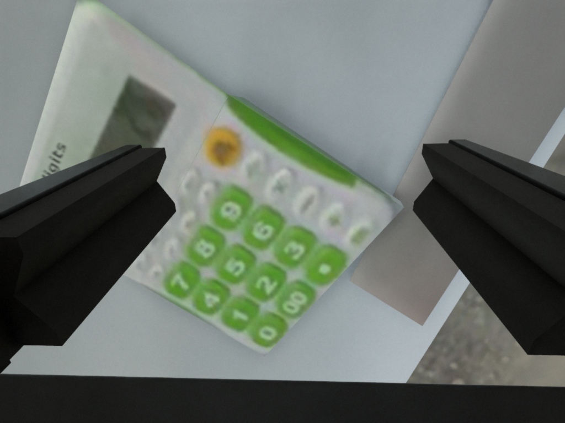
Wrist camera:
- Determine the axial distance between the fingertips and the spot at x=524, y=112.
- around 1.4 inches
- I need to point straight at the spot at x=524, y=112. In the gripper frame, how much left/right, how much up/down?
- 3.8 inches right, 0.6 inches up
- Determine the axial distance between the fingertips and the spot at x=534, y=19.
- around 1.6 inches
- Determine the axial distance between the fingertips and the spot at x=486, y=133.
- around 1.5 inches
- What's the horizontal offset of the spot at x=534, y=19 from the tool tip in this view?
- 3.6 inches right
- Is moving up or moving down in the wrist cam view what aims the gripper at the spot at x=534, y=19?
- up
